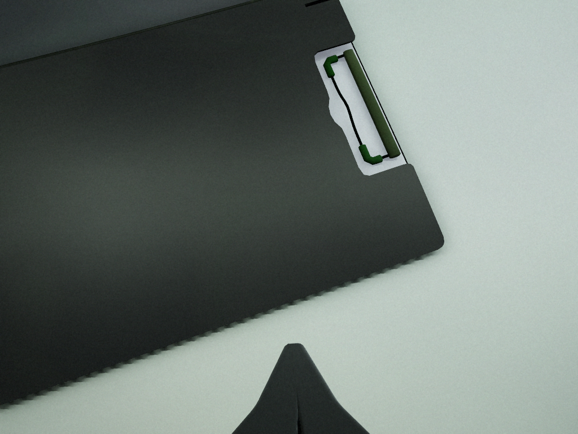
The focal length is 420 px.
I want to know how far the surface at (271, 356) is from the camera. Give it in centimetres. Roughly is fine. 27cm, roughly.
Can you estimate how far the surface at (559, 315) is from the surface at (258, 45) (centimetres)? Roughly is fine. Looks like 28cm.
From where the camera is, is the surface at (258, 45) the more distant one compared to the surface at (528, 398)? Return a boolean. True
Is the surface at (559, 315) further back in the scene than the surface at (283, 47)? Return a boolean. False
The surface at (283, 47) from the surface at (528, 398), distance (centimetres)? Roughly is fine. Best guess: 29cm.
